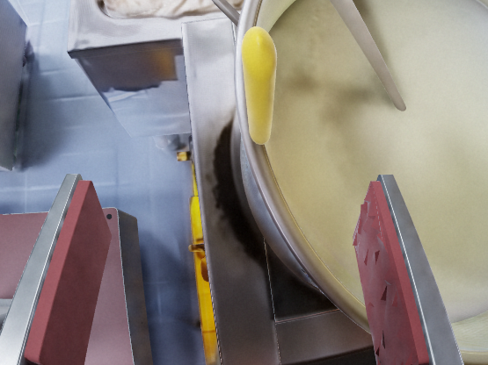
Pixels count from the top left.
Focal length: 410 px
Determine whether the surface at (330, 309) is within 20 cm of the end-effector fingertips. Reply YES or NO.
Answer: NO.
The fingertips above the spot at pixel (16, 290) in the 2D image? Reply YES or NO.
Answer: YES.
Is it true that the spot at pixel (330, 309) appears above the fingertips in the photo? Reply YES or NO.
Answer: NO.
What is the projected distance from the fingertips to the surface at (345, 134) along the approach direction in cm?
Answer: About 18.4 cm.
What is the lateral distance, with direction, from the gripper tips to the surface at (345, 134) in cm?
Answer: Right by 8.5 cm.
